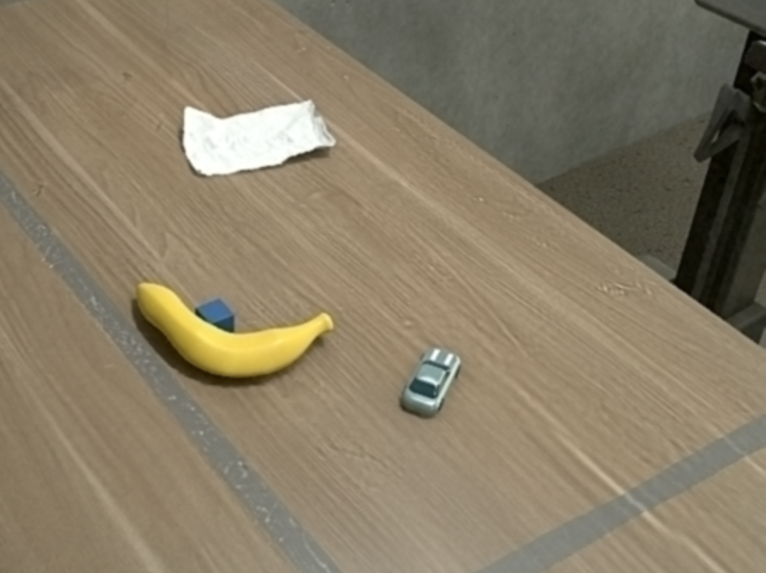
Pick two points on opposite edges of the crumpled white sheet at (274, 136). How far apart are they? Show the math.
True size ≈ 15.8 cm
Edge pixels: (184, 141), (330, 133)
Size in pixels = √((330 − 184)² + (141 − 133)²) = 146 px
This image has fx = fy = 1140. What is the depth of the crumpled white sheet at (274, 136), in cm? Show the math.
Depth = focal length × true size ÷ size in pixels = 1140 × 15.8 ÷ 146 = 123.4 cm
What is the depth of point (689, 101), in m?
2.967
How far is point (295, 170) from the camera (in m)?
1.200
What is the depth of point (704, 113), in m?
3.034
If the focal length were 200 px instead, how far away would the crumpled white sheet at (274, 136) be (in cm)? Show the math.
Depth = focal length × true size ÷ size in pixels = 200 × 15.8 ÷ 146 = 21.6 cm
